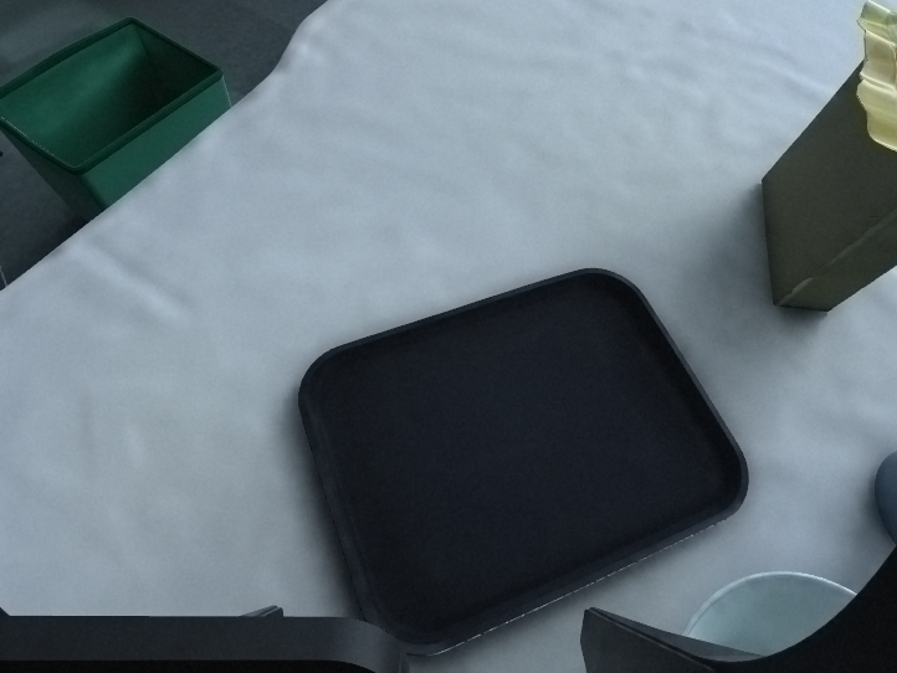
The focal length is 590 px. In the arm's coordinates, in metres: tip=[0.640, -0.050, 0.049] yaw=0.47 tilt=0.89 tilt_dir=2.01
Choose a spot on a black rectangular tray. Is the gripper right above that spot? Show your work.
Black rectangular tray: at (429, 469)
Going straight down, the gripper lands at: (424, 629)
Offset right in the picture ≈ 0.000 m
Offset up in the picture ≈ 0.071 m
Picture right, in the arm's axes = (cos(yaw), sin(yaw)) = (cos(0.47), sin(0.47)) = (0.892, 0.453)
Picture up, in the arm's axes = (-sin(yaw), cos(yaw)) = (-0.453, 0.892)
Move = offset right × picture right + offset up × picture up = 0.000 × (0.892, 0.453) + 0.071 × (-0.453, 0.892) = (-0.032, 0.063) m
Target = tip + move = (0.640, -0.050) + (-0.032, 0.063) = (0.608, 0.013) m
Distance to move = √((-0.032)² + 0.063²) = 0.071 m
Lined up (within 0.02 m)? 0.071 ≥ 0.02, so no
